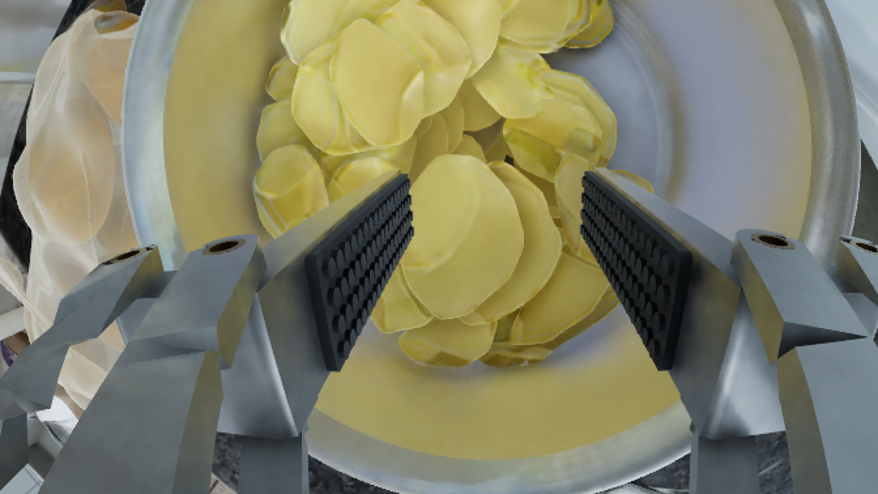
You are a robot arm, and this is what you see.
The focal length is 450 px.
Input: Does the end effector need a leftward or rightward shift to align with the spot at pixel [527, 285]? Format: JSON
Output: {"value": "right"}
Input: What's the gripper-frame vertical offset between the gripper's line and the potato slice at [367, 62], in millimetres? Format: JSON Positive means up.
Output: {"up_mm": 49}
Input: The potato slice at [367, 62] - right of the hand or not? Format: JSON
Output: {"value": false}
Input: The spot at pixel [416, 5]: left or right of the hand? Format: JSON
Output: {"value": "left"}
